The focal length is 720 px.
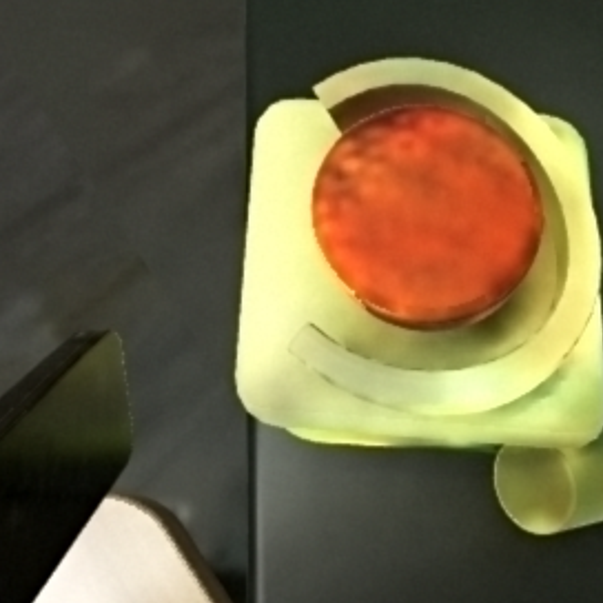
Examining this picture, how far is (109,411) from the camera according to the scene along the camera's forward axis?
0.366 feet

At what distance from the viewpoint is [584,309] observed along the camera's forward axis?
0.126 m

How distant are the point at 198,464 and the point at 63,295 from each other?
354 mm

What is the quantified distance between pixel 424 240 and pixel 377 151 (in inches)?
0.71

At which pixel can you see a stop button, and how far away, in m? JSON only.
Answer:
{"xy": [471, 313], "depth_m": 0.117}

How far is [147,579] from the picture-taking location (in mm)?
386

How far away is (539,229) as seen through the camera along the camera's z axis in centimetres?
11.8

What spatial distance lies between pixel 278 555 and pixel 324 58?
0.490ft

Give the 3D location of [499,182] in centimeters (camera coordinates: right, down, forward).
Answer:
(3.4, -2.0, 11.8)

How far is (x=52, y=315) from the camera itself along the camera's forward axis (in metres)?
1.221

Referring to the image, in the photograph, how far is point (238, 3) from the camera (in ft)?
4.376

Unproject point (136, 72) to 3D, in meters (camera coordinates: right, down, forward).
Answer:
(-0.285, -0.414, 1.323)

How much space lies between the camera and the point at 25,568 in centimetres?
9.0

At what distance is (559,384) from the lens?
0.137 m
